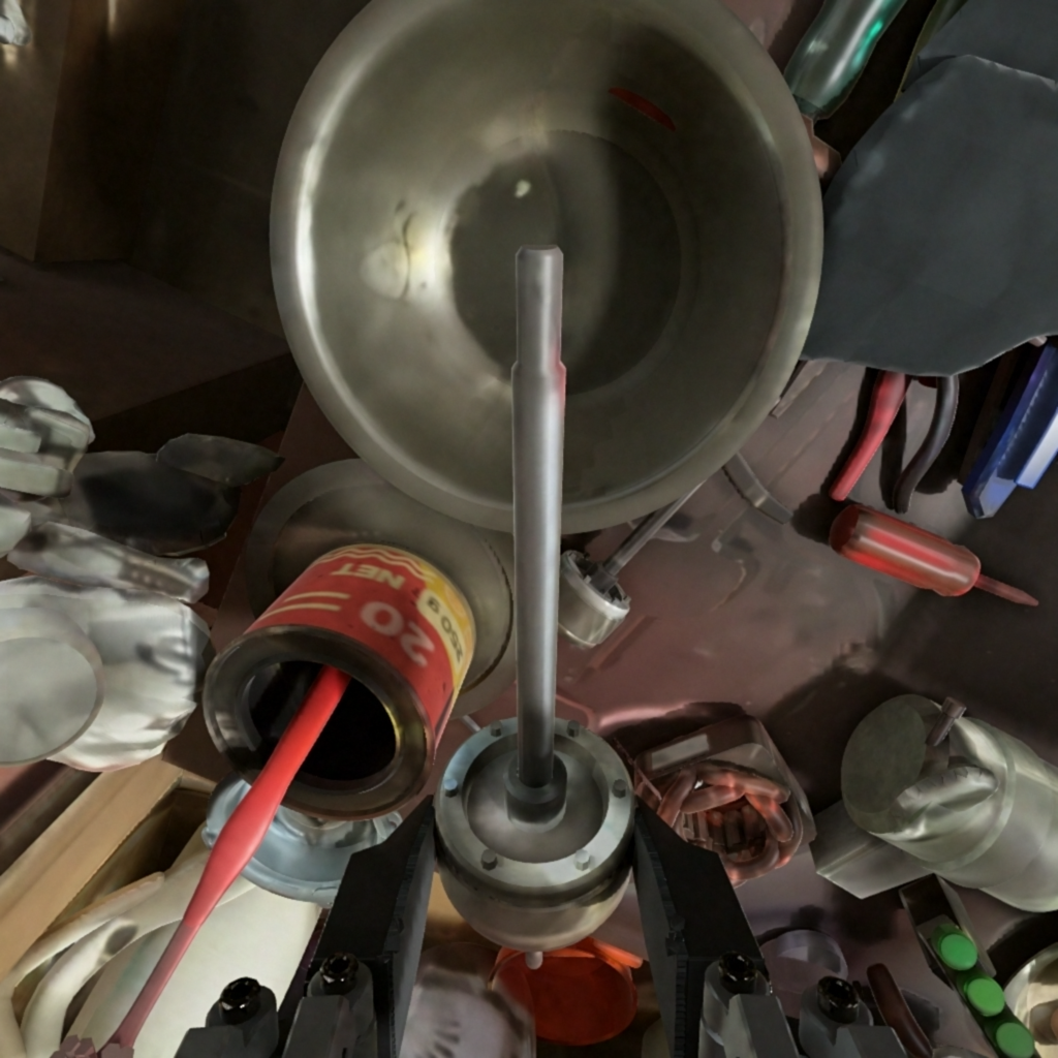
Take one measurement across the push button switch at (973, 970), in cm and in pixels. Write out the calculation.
True span: about 2.6 cm
Opposite edges: (947, 985), (991, 961)
Span in the image = sqrt((991 - 947)^2 + (985 - 961)^2) = 50 px
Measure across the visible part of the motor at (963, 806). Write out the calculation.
True span: about 7.3 cm
Opposite edges: (924, 868), (1010, 735)
Span in the image = sqrt((1010 - 924)^2 + (868 - 735)^2) = 158 px
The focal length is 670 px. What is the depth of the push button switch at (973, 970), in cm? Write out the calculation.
Distance = focal length * true span / span in the image = 670 * 2.6 / 50 = 34.8 cm
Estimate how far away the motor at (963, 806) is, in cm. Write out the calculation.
Distance = focal length * true span / span in the image = 670 * 7.3 / 158 = 31.0 cm
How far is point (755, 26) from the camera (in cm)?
24.6
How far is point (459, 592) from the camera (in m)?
0.282
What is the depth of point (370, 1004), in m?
0.098
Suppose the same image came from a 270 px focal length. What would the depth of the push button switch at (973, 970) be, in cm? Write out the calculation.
Distance = focal length * true span / span in the image = 270 * 2.6 / 50 = 14.0 cm
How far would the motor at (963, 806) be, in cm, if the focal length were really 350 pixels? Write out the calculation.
Distance = focal length * true span / span in the image = 350 * 7.3 / 158 = 16.2 cm
